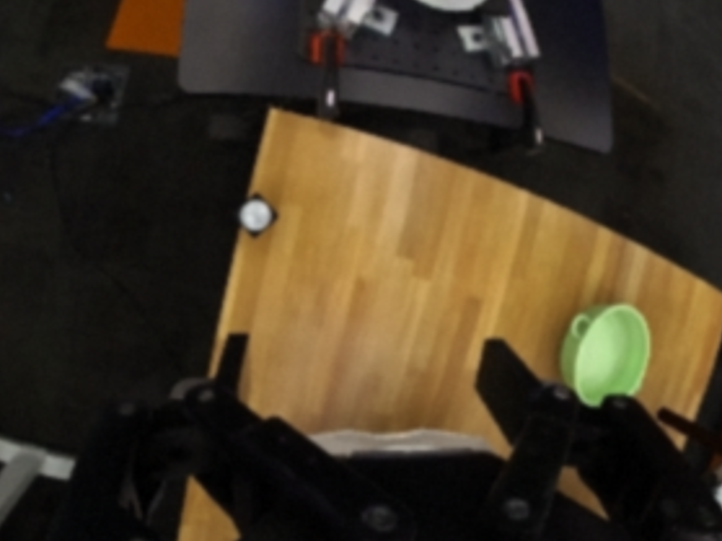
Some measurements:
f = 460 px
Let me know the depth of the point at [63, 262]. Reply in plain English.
Roughly 108.4 cm.
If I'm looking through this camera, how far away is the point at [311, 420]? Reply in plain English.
Roughly 55.1 cm from the viewpoint.
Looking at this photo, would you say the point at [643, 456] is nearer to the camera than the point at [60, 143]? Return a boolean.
true
